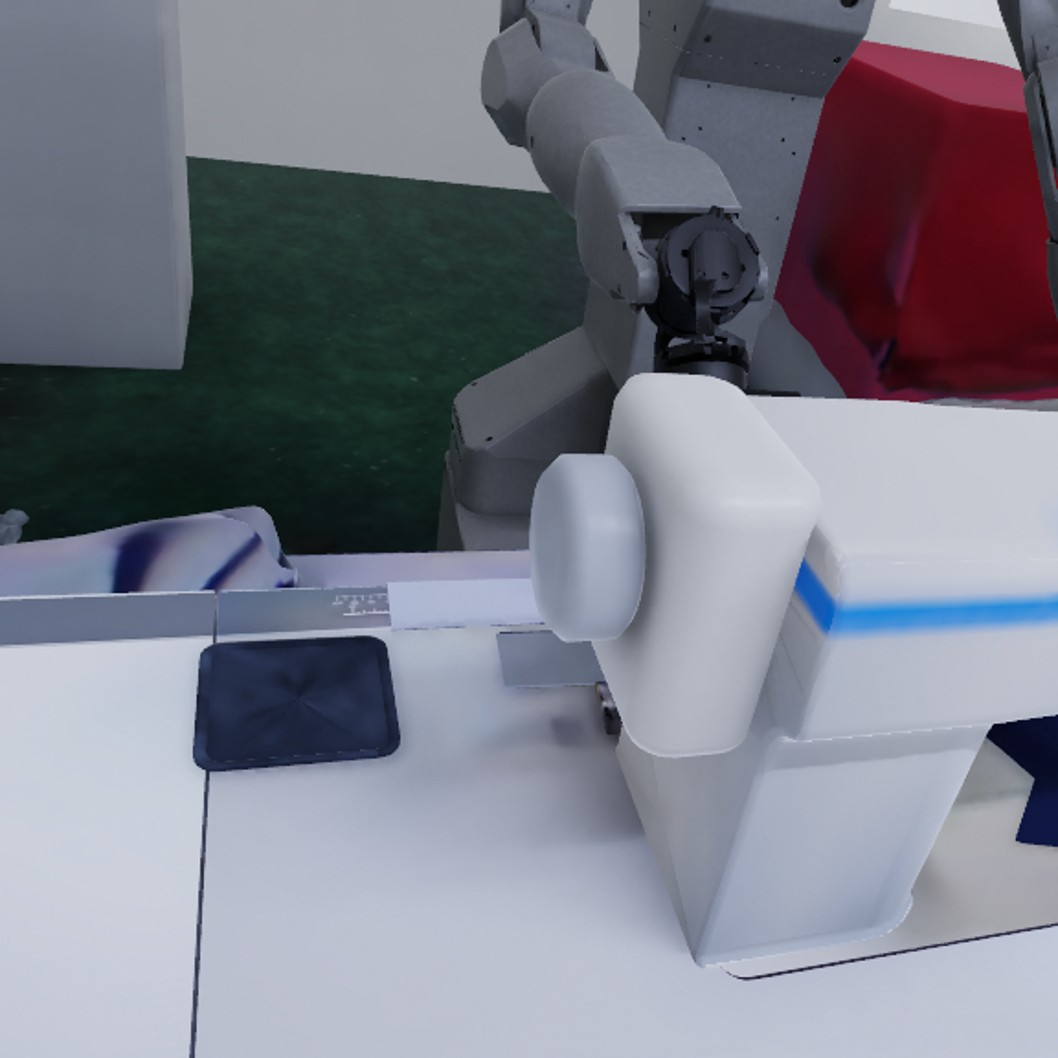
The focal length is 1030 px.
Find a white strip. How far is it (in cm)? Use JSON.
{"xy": [471, 599], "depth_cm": 65.2}
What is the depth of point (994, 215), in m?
2.07
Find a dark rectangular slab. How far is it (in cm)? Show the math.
Location: (315, 717)
Opposite edges: (196, 707), (394, 697)
Span in the image = √((394 − 196)² + (707 − 697)²) = 198 px
True span ≈ 10.0 cm
Depth = focal length × true span ÷ span in the image = 1030 × 10.0 ÷ 198 = 52.0 cm
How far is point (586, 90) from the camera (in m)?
0.83
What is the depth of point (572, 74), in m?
0.86
